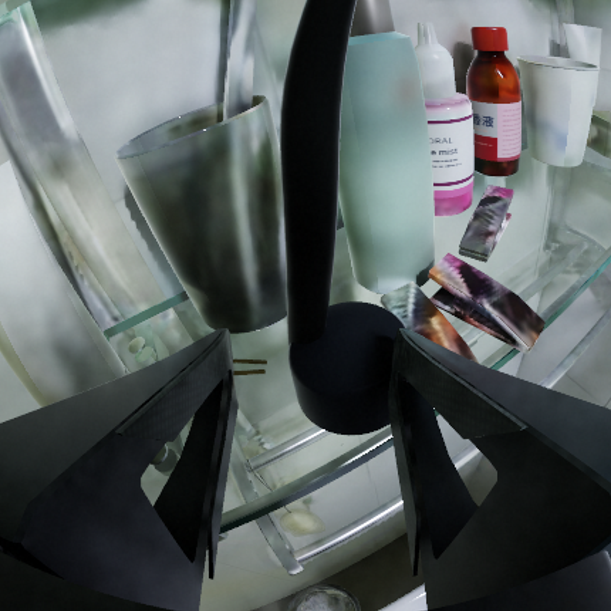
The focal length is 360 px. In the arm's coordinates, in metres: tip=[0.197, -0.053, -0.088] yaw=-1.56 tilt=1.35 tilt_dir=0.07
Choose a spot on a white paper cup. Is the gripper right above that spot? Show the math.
White paper cup: pixel (549, 90)
Spot straight below the gripper: (319, 374)
Offset right in the picture ≈ 0.182 m
Offset up in the picture ≈ 0.164 m
Picture right, in the arm's axes = (cos(yaw), sin(yaw)) = (cos(-1.56), sin(-1.56)) = (0.011, -1.000)
Picture up, in the arm's axes = (-sin(yaw), cos(yaw)) = (1.000, 0.011)
Move = offset right × picture right + offset up × picture up = 0.182 × (0.011, -1.000) + 0.164 × (1.000, 0.011) = (0.166, -0.180) m
New position = tip + move = (0.197, -0.053) + (0.166, -0.180) = (0.363, -0.233) m
Length of the move = √(0.166² + (-0.180)²) = 0.245 m
Lined up (within 0.02 m)? 0.245 ≥ 0.02, so no
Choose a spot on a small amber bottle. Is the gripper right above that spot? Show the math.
Small amber bottle: pixel (490, 125)
Spot straight below the gripper: (319, 374)
Offset right in the picture ≈ 0.127 m
Offset up in the picture ≈ 0.156 m
Picture right, in the arm's axes = (cos(yaw), sin(yaw)) = (cos(-1.56), sin(-1.56)) = (0.011, -1.000)
Picture up, in the arm's axes = (-sin(yaw), cos(yaw)) = (1.000, 0.011)
Move = offset right × picture right + offset up × picture up = 0.127 × (0.011, -1.000) + 0.156 × (1.000, 0.011) = (0.157, -0.125) m
New position = tip + move = (0.197, -0.053) + (0.157, -0.125) = (0.354, -0.178) m
Length of the move = √(0.157² + (-0.125)²) = 0.201 m
Lined up (within 0.02 m)? 0.201 ≥ 0.02, so no
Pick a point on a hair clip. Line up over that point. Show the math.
Hair clip: pixel (495, 205)
Spot straight below the gripper: (319, 374)
Offset right in the picture ≈ 0.098 m
Offset up in the picture ≈ 0.093 m
Picture right, in the arm's axes = (cos(yaw), sin(yaw)) = (cos(-1.56), sin(-1.56)) = (0.011, -1.000)
Picture up, in the arm's axes = (-sin(yaw), cos(yaw)) = (1.000, 0.011)
Move = offset right × picture right + offset up × picture up = 0.098 × (0.011, -1.000) + 0.093 × (1.000, 0.011) = (0.094, -0.097) m
New position = tip + move = (0.197, -0.053) + (0.094, -0.097) = (0.291, -0.150) m
Length of the move = √(0.094² + (-0.097)²) = 0.135 m
Lined up before moving (within 0.02 m)? 0.135 ≥ 0.02, so no
